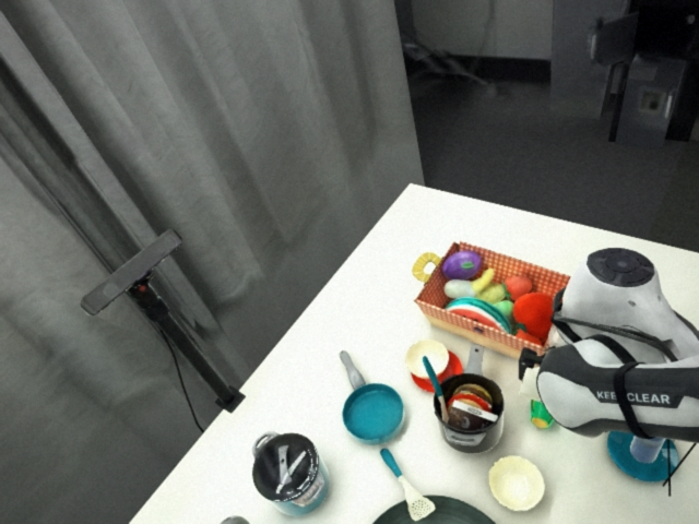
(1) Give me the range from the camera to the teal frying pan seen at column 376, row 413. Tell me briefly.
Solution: It's 37.2 in away.
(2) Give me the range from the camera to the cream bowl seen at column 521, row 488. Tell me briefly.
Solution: It's 31.7 in away.
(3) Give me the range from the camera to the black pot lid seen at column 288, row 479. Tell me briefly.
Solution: It's 31.6 in away.
